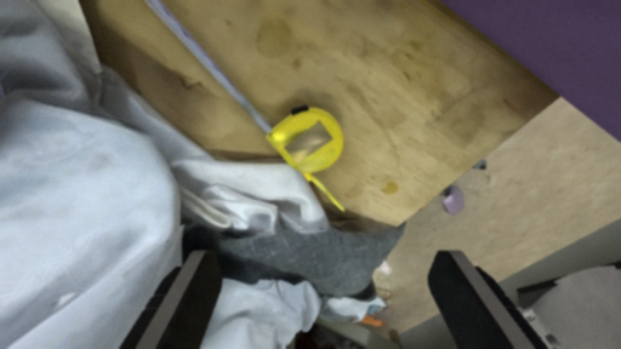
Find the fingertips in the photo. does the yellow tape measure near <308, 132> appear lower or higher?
Higher.
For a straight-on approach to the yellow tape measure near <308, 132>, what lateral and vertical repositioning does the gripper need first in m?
0.008 m to the left and 0.012 m up.
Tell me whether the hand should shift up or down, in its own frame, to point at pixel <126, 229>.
Down.
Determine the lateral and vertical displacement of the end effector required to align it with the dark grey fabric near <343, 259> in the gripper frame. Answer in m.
0.033 m to the right and 0.142 m down.
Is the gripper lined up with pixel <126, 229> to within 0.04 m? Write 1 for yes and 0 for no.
0
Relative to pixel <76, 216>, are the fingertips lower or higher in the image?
Lower.
